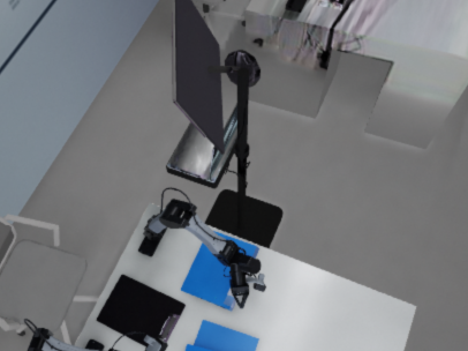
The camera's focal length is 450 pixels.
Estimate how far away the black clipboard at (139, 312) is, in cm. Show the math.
Actual span ~ 31.2 cm
Endpoints: (108, 296), (172, 329)
Span in the image = sqrt((172 - 108)**2 + (329 - 296)**2) = 72 px
Depth = focal length * actual span / span in the image = 450 * 31.2 / 72 = 195.0 cm
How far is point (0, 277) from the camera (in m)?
2.36
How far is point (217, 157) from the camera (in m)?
1.84
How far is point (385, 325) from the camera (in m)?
1.71
